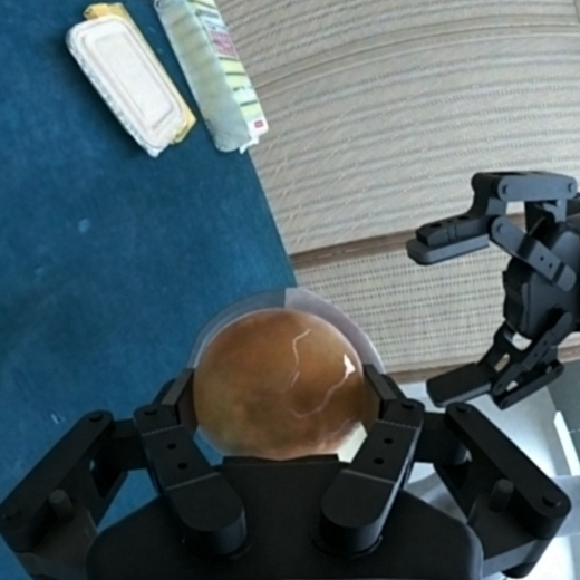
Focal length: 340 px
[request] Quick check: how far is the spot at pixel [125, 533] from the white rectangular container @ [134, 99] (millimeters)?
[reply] 410 mm
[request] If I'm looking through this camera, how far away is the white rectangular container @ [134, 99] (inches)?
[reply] 12.8 in
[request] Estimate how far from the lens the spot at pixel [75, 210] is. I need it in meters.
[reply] 0.271 m
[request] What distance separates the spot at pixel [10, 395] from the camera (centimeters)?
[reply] 18.1 cm
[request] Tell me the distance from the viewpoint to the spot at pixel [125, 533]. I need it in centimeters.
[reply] 5.1 cm
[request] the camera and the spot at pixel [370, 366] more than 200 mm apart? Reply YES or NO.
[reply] NO
